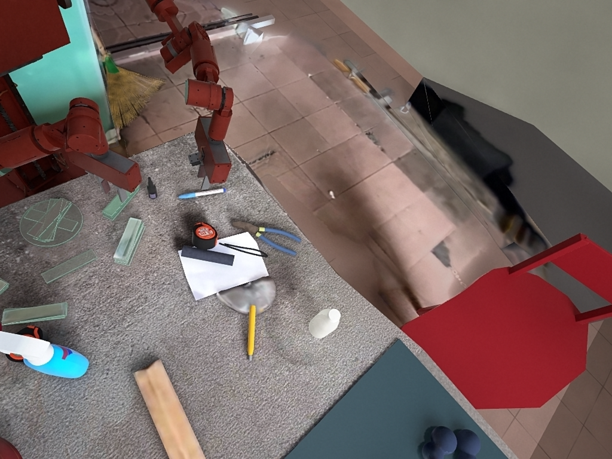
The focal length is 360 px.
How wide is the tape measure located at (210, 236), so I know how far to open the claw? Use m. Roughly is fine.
0.07
